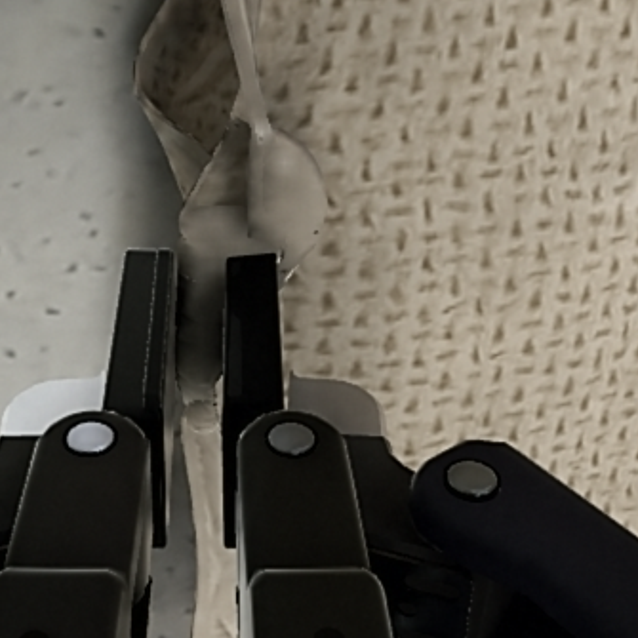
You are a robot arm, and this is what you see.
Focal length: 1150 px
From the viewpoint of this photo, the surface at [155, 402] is 13.2 centimeters away.
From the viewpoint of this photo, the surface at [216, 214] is 15.8 centimeters away.
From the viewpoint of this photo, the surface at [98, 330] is 25.5 centimeters away.
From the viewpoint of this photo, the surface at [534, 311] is 17.9 centimeters away.
